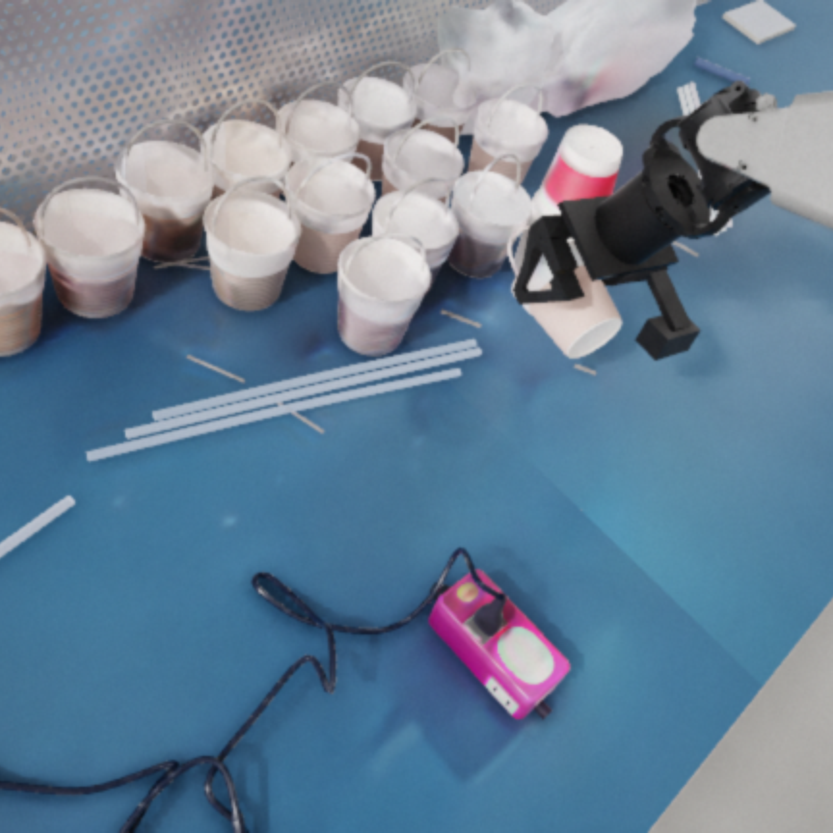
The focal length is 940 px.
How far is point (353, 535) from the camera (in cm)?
69.4
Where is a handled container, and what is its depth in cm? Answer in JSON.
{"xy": [243, 267], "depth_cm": 73.8}
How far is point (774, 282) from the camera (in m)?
1.039
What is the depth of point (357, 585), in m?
0.671
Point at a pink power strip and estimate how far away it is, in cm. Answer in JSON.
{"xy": [535, 673], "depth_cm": 63.2}
